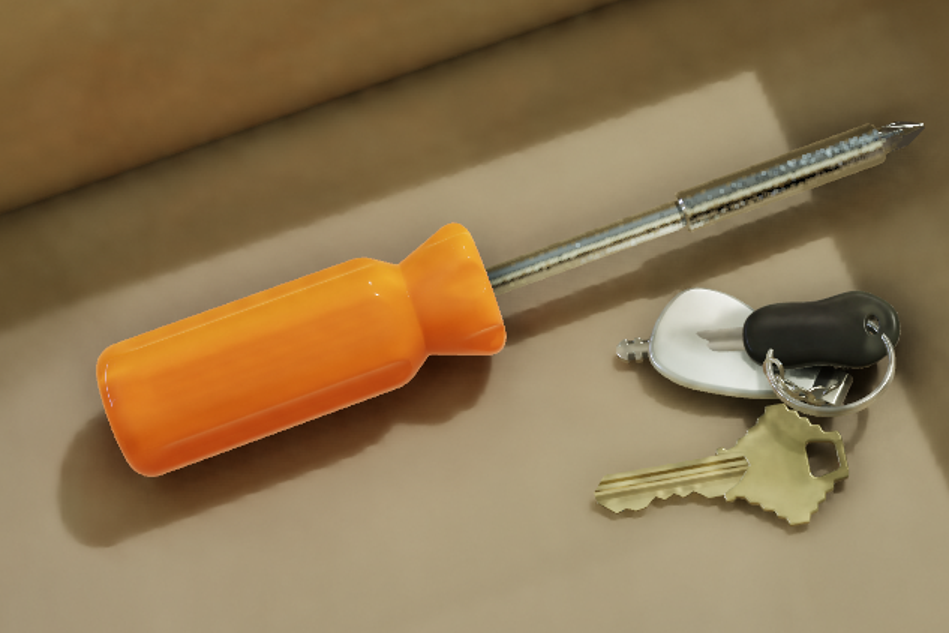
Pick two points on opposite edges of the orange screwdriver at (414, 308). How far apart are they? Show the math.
True span ≈ 19.0 cm
Opposite edges: (108, 420), (923, 123)
Apparent span = √((923 - 108)² + (420 - 123)²) = 867 px
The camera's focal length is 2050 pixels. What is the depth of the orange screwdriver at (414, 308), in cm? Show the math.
Depth = focal length · true span / apparent span = 2050 · 19.0 / 867 = 44.9 cm
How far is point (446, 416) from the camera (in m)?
0.458
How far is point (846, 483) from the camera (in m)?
0.440
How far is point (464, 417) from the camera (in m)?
0.458
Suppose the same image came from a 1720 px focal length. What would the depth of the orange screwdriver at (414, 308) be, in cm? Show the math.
Depth = focal length · true span / apparent span = 1720 · 19.0 / 867 = 37.7 cm
